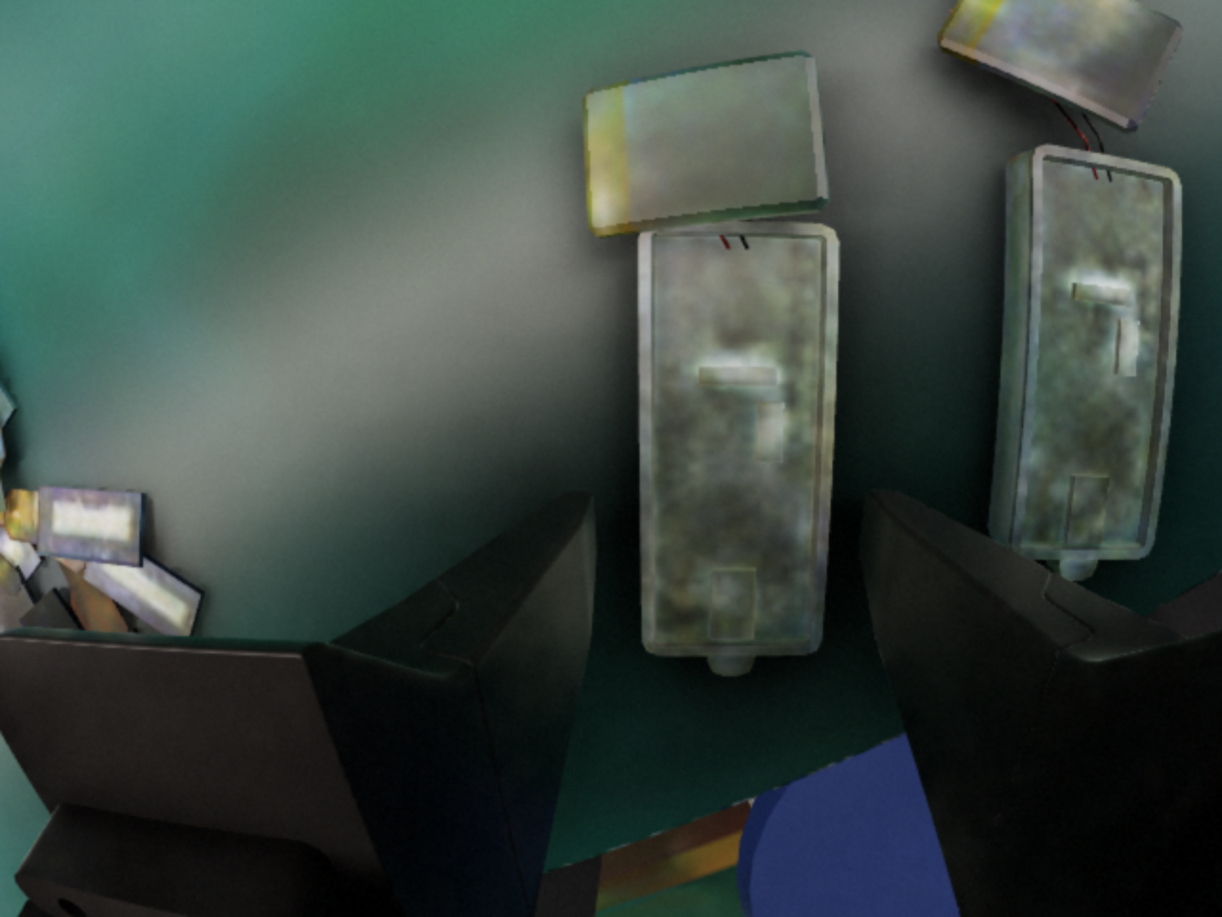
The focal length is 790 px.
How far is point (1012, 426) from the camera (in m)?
0.10
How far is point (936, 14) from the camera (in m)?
0.09
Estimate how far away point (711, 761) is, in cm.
12.8
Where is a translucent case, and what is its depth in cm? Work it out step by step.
Position in the image: (737, 293)
Endpoints: (639, 377), (836, 355)
Size in pixels = √((836 − 639)² + (377 − 355)²) = 198 px
True size ≈ 2.6 cm
Distance from the camera = focal length × true size / size in pixels = 790 × 2.6 / 198 = 10.4 cm
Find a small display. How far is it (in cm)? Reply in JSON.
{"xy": [73, 518], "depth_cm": 11.1}
